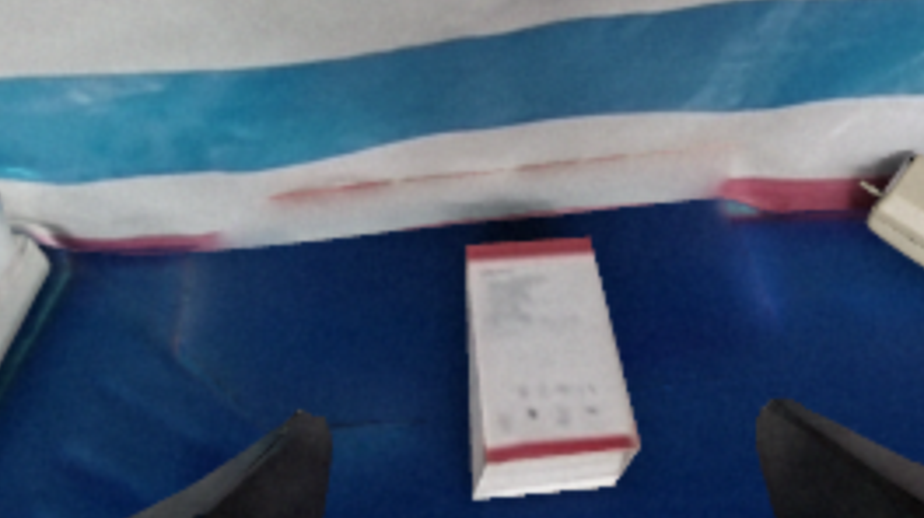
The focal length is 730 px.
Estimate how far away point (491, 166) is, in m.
0.430
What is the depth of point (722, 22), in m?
0.370
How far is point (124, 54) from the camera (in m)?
0.333
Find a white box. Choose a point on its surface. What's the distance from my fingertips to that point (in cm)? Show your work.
Where the fingertips would meet: pixel (535, 403), depth ~ 14.1 cm
White box: pixel (540, 383), depth ~ 35.0 cm
Forward = object depth - fingertip depth = 35.0 - 14.1 = 20.9 cm
Right of the fingertips ~ 1.8 cm
Down from the fingertips ~ 3.2 cm
Total distance = sqrt(forward**2 + right**2 + down**2) = sqrt(20.9**2 + 1.8**2 + 3.2**2) = 21.2 cm
